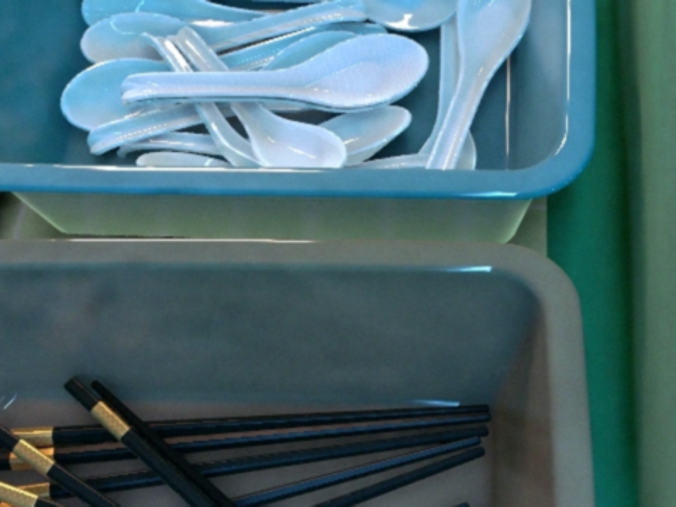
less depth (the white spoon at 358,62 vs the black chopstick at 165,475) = black chopstick
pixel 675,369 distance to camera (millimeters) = 459
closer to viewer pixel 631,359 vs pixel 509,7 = pixel 631,359
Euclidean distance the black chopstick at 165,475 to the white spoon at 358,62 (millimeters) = 244
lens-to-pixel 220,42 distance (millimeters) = 722
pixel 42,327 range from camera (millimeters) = 580
